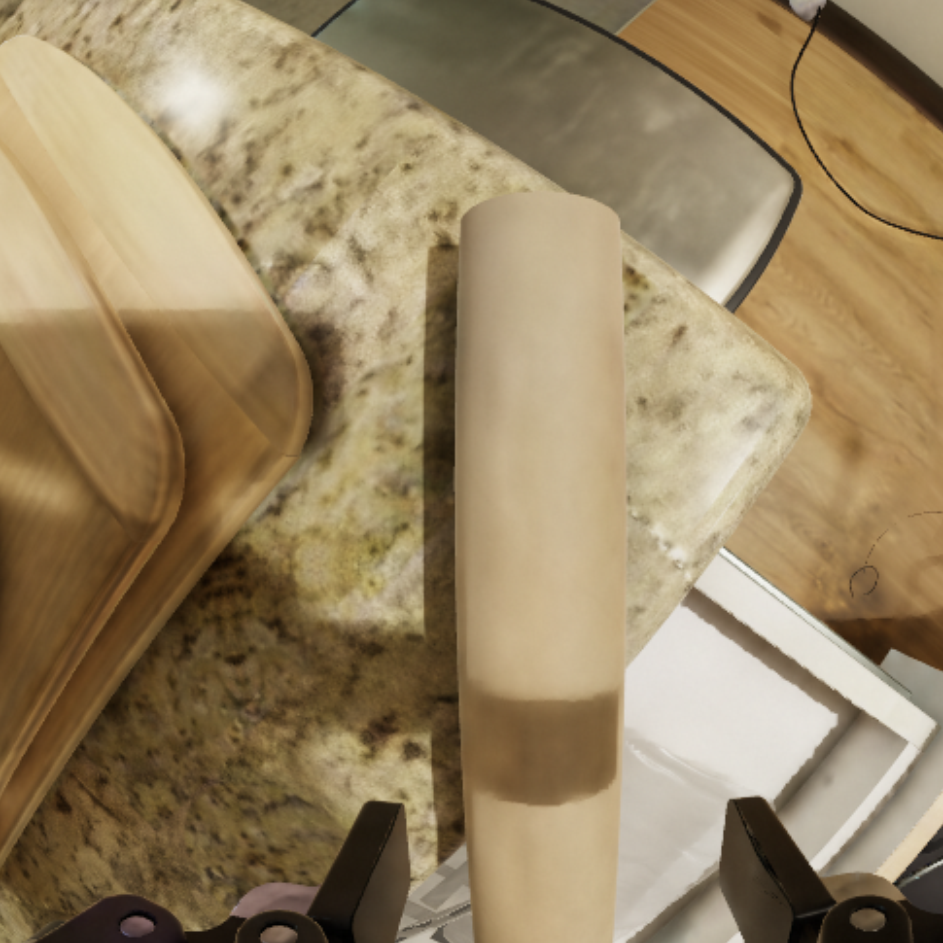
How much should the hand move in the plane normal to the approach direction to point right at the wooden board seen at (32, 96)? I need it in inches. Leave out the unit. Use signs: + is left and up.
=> (10, 9)
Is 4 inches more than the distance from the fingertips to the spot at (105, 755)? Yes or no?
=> no
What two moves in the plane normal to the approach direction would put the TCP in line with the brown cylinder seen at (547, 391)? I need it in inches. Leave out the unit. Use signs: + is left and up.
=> (0, 4)
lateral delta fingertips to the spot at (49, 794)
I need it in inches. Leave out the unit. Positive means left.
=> 9
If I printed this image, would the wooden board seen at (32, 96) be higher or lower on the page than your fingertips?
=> higher
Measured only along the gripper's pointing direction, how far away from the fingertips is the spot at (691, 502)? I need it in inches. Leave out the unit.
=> 3
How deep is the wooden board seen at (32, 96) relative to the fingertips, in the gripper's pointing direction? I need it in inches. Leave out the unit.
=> 2
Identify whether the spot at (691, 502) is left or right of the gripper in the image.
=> right
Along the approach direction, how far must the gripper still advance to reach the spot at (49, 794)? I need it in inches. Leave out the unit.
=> 3
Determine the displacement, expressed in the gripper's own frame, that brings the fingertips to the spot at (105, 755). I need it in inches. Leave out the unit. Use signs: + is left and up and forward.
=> (7, -2, 3)
